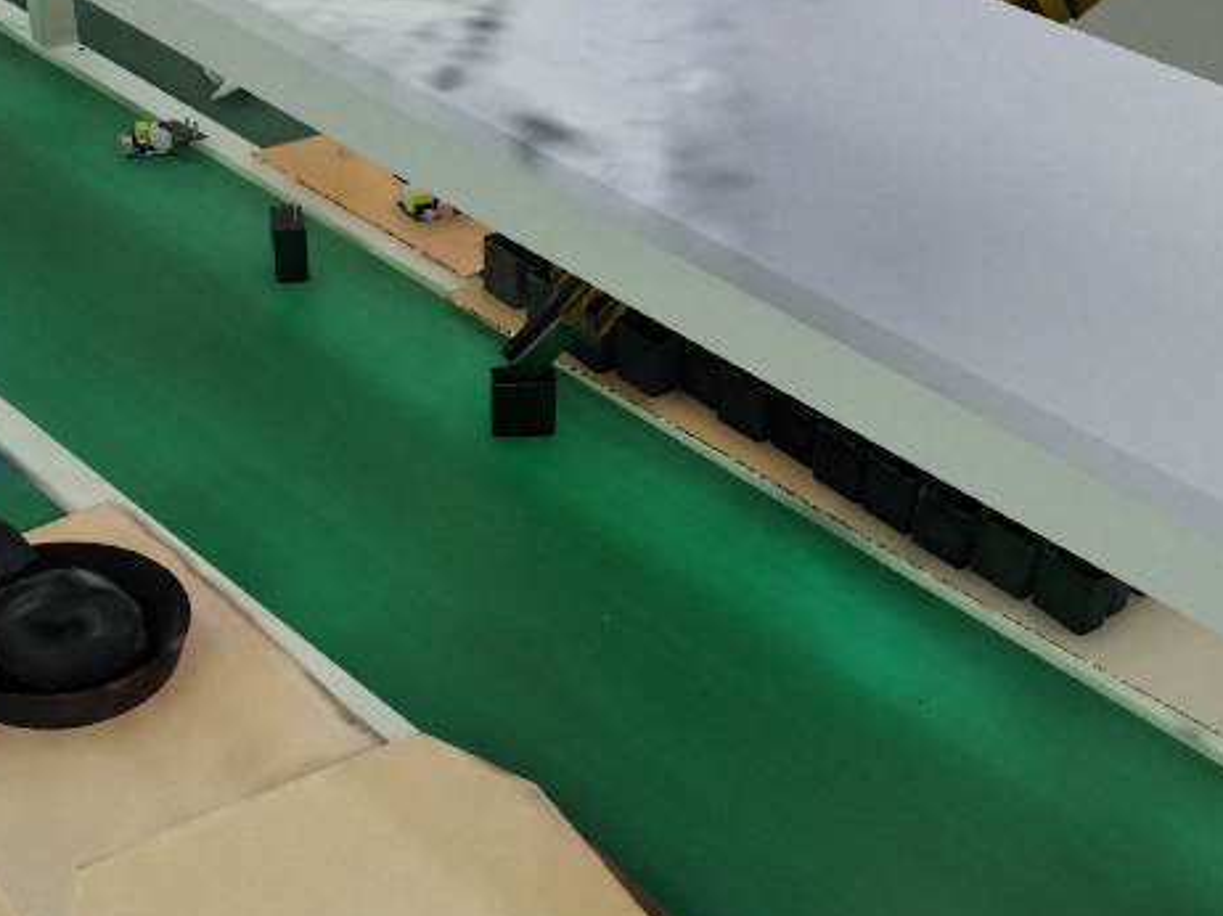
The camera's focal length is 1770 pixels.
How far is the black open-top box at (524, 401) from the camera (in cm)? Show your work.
Actual size: about 5.4 cm
Endpoints: (489, 401), (555, 401)
Size in the image = 555 - 489 = 66 px
Distance = focal length * actual size / size in the image = 1770 * 5.4 / 66 = 144.8 cm
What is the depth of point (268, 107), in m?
1.931
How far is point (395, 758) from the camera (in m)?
1.023
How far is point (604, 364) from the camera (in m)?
1.555
